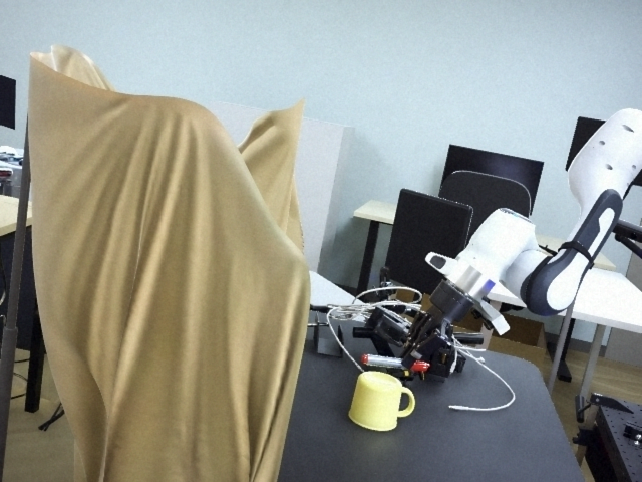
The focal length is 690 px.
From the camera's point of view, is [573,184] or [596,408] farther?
[596,408]

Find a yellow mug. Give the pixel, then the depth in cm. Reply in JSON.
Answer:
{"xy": [367, 403], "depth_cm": 129.8}

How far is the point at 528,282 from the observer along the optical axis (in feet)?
4.04

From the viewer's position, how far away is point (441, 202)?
2.99 meters

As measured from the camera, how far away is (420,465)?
1202 mm

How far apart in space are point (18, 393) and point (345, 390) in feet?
5.78

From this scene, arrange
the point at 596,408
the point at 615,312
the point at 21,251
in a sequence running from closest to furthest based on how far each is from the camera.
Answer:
the point at 21,251 → the point at 596,408 → the point at 615,312

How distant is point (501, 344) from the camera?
2857 millimetres

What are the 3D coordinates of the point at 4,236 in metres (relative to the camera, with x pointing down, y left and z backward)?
(-0.014, 0.994, -2.165)

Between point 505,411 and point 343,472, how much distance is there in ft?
1.74

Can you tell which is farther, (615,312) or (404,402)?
(615,312)

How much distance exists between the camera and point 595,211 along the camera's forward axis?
4.034 ft

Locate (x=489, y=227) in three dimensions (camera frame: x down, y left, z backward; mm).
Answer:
(-25, -310, -1274)

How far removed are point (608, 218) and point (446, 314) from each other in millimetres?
336

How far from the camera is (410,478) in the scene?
3.777ft

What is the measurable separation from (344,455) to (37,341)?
5.586 feet

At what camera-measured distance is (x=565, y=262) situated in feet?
4.01

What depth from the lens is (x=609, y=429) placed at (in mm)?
1507
